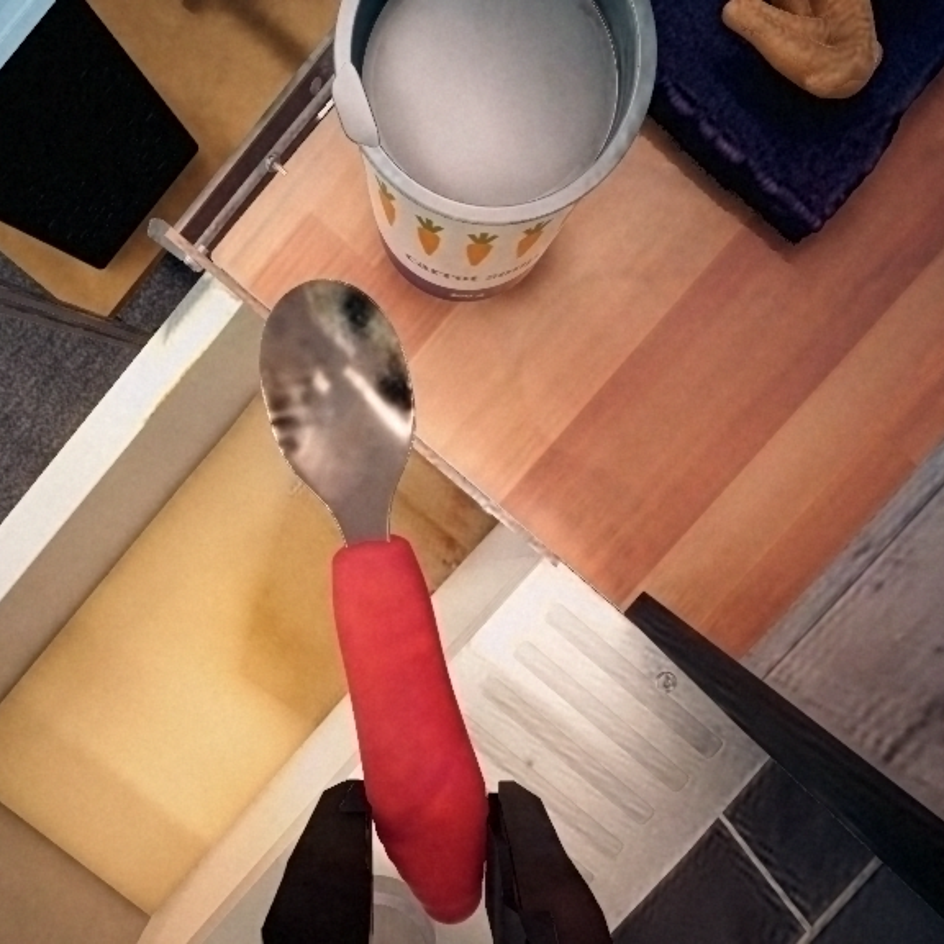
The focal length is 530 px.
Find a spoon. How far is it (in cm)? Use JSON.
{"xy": [341, 433], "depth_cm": 10.7}
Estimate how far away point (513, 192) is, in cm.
11.9
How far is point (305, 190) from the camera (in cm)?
18.4
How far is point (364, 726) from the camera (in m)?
0.100
